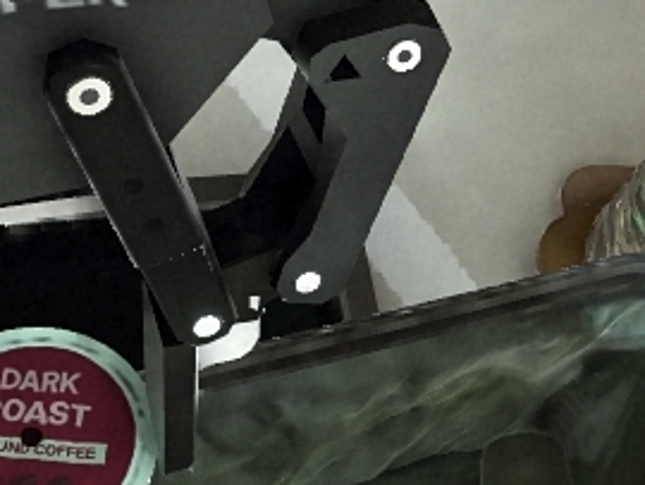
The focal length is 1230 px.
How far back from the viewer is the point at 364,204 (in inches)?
8.17

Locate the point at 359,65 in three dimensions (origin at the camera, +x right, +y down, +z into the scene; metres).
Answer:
(0.006, -0.027, 0.188)

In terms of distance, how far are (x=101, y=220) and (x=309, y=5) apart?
1.542ft

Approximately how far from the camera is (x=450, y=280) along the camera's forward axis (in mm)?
663

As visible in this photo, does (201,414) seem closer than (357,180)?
No

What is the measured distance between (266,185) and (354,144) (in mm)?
34

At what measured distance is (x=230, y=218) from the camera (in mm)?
223

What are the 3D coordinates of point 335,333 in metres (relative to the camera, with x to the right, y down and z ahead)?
(0.004, 0.029, 0.402)

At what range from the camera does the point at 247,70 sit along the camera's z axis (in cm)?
69.7

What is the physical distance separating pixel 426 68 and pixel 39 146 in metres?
0.060

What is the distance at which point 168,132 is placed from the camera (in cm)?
19.0

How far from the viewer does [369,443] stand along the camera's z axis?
0.500 metres

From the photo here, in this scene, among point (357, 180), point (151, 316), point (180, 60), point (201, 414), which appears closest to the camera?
point (180, 60)

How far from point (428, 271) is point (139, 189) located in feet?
1.594

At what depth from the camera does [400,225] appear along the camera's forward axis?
672 millimetres

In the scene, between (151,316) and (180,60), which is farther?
(151,316)

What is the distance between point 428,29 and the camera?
0.187 m
